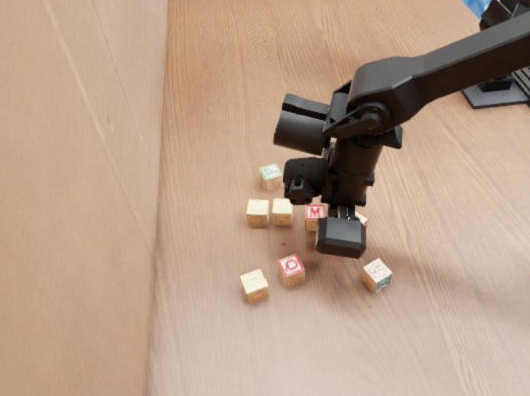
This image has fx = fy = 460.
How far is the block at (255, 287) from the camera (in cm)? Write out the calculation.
Actual span ≈ 3.9 cm
Endpoints: (250, 273), (260, 299)
Span in the image = √((260 − 250)² + (299 − 273)²) = 28 px
Distance = focal length × actual span / span in the image = 460 × 3.9 / 28 = 64.1 cm
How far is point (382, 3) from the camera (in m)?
1.253
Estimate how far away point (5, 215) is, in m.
0.282
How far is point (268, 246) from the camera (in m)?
0.700
